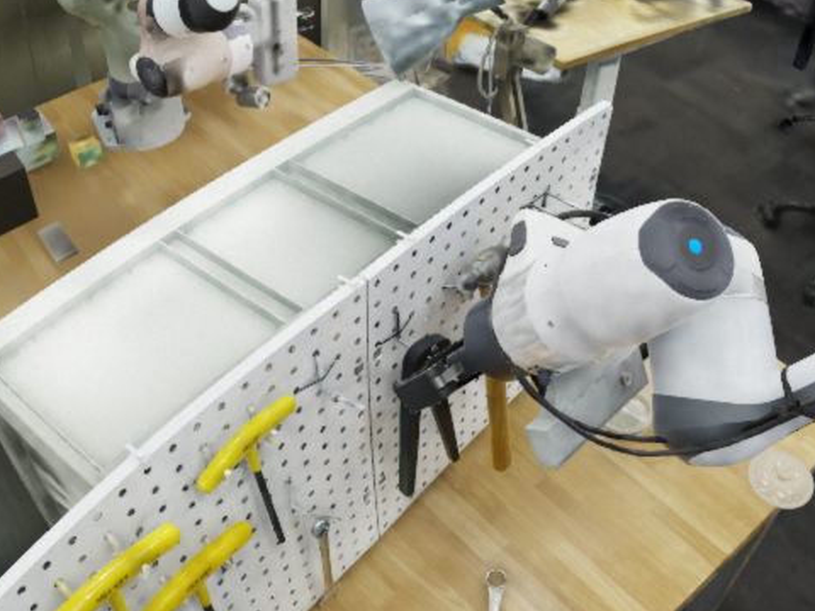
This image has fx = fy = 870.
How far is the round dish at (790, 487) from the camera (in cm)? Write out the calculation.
Physical size: about 9.6 cm
Edge pixels: (748, 463), (811, 495)
Size in pixels = sqrt((811 - 748)^2 + (495 - 463)^2) = 71 px
Distance from the camera = focal length * physical size / size in pixels = 870 * 9.6 / 71 = 117.6 cm
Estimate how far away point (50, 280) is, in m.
1.221
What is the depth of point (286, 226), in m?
0.779
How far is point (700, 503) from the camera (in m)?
1.097
